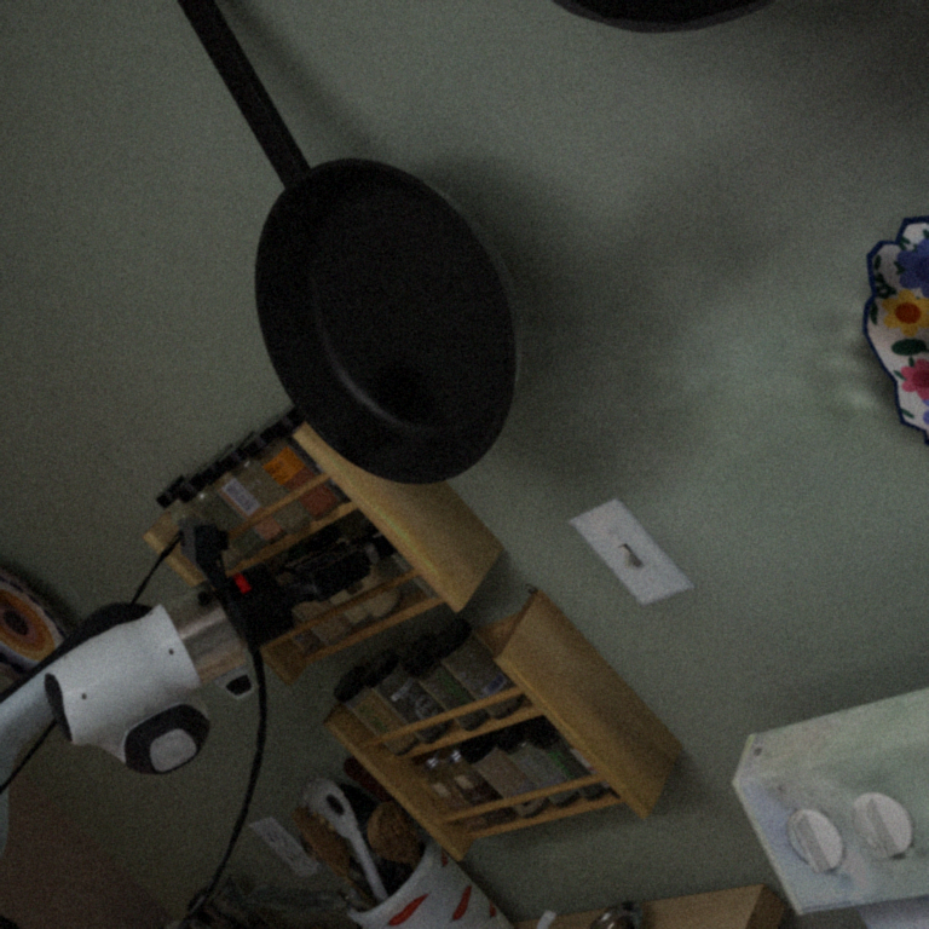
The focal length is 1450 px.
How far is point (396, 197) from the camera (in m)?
1.16
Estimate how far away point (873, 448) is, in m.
1.17
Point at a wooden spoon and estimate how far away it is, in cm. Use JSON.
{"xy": [391, 831], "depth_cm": 173.9}
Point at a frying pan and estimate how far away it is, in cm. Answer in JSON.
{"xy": [428, 381], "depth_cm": 120.9}
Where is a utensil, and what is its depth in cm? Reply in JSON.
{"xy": [317, 896], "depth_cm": 182.6}
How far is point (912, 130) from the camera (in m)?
0.99
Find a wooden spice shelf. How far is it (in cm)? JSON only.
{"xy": [630, 765], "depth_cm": 145.5}
